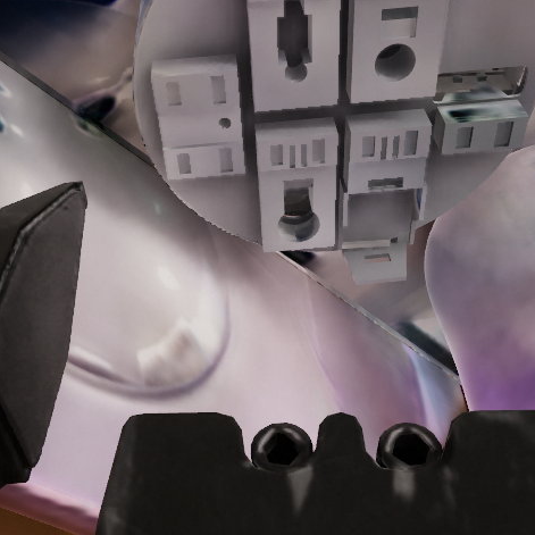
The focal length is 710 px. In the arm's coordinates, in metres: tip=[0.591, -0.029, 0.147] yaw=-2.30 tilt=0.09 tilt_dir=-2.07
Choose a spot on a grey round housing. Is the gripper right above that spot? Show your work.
Grey round housing: at (295, 73)
Where the gripper would land: (279, 50)
Error right in the image ~ 0.004 m
Error up in the image ~ -0.004 m
Image right, in the arm's axes = (cos(yaw), sin(yaw)) = (cos(-2.30), sin(-2.30)) = (-0.666, -0.746)
Image up, in the arm's axes = (-sin(yaw), cos(yaw)) = (0.746, -0.666)
Move = error right * image right + error up * image up = 0.004 * (-0.666, -0.746) + (-0.004) * (0.746, -0.666) = (-0.006, 0.000) m
Goal = tip + move = (0.591, -0.029) + (-0.006, 0.000) = (0.585, -0.029) m
Distance to move = sqrt((-0.006)**2 + 0.000**2) = 0.006 m
Lined up (within 0.02 m)? 0.006 < 0.02, so yes
